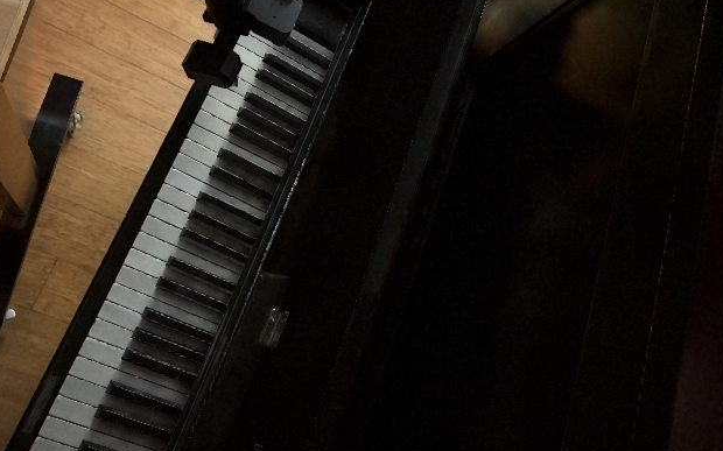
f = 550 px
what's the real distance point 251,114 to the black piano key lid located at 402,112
Roughly 22.0 cm.
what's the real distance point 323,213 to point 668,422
Roughly 47.6 cm.
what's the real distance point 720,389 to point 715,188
Roughly 9.6 cm.
